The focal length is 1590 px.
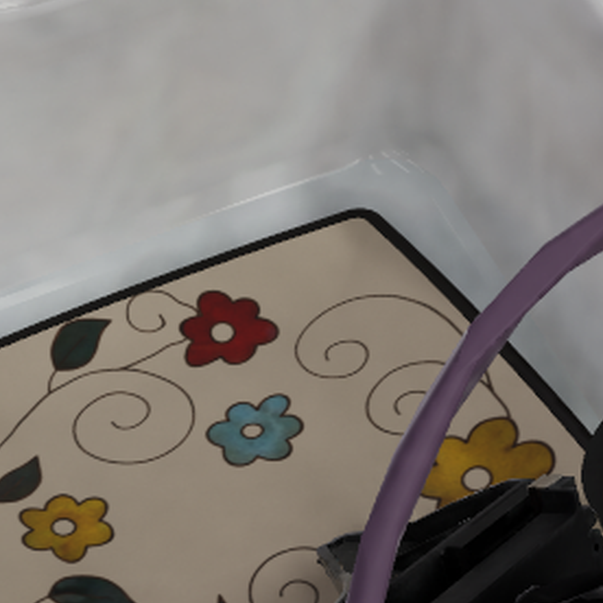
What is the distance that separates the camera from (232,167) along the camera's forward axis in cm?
66.3

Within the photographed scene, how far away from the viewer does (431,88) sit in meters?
0.664

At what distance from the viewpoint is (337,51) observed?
0.641 metres

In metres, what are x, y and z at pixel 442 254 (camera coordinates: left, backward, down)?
(-0.058, -0.668, -0.019)

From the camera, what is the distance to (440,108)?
0.668m

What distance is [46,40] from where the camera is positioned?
56.3 centimetres

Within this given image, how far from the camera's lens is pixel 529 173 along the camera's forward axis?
0.622 metres

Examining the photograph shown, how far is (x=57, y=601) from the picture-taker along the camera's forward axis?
52.4cm

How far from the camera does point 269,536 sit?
1.783ft

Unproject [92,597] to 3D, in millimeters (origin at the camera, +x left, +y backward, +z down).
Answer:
(70, -528, 100)

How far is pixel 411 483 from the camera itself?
0.278m

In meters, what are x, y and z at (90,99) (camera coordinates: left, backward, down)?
(0.079, -0.599, -0.076)
